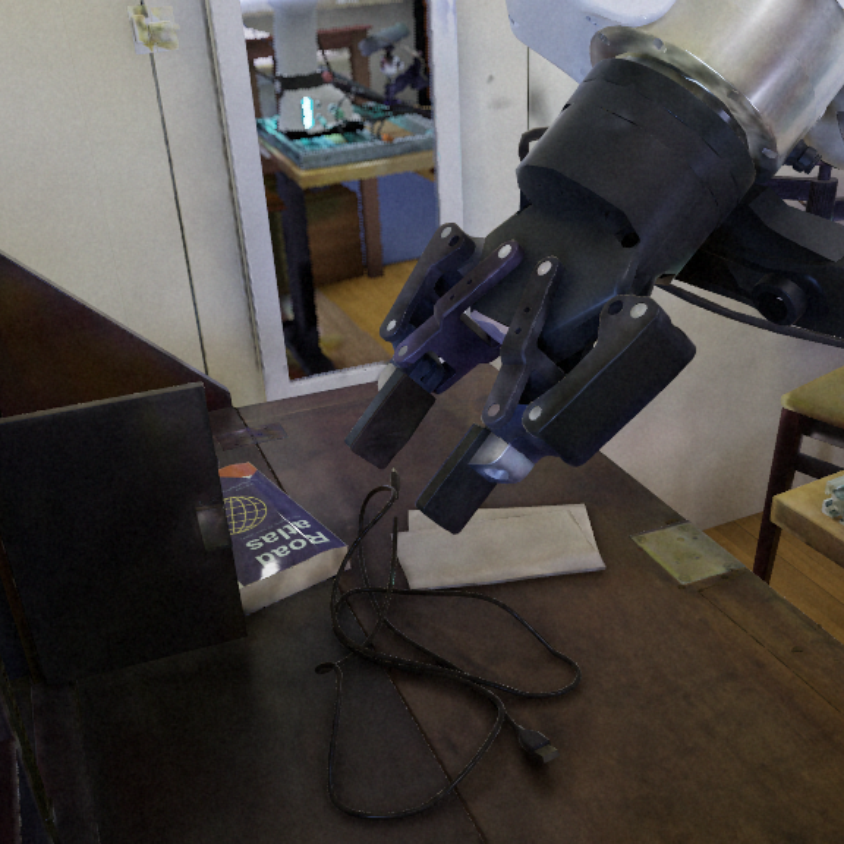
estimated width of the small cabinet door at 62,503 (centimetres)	15
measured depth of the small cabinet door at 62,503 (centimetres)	66
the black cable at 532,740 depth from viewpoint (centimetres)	64
